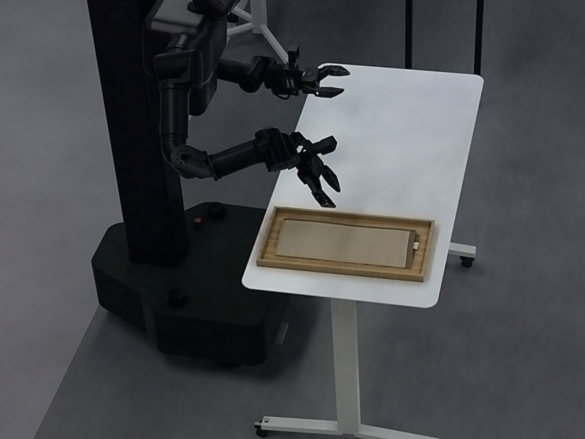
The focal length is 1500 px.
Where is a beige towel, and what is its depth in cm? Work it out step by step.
Pixel: (363, 242)
Edges: (278, 235), (416, 249)
Apparent size = sqrt((416 - 278)**2 + (249 - 235)**2) = 139 px
Physical size ~ 42.7 cm
Depth = focal length * physical size / apparent size = 1500 * 42.7 / 139 = 460.8 cm
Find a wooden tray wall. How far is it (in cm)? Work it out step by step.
Pixel: (320, 269)
Edges: (256, 262), (423, 278)
Apparent size = sqrt((423 - 256)**2 + (278 - 262)**2) = 168 px
Physical size ~ 50.8 cm
Depth = focal length * physical size / apparent size = 1500 * 50.8 / 168 = 453.6 cm
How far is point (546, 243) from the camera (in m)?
5.765
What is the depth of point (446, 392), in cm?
519.2
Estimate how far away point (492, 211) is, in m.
5.926
